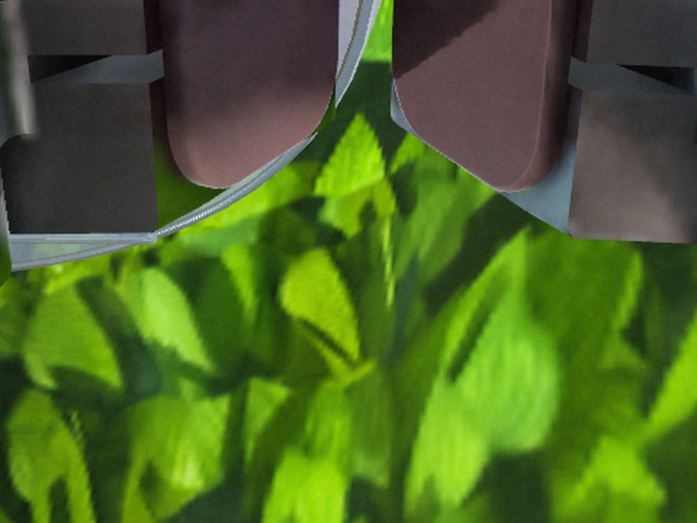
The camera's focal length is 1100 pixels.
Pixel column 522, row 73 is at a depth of 105mm.
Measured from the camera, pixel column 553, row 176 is 108mm away.
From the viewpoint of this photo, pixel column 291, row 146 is 123mm away.
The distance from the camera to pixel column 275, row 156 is 120mm.
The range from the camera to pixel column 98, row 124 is 102mm.
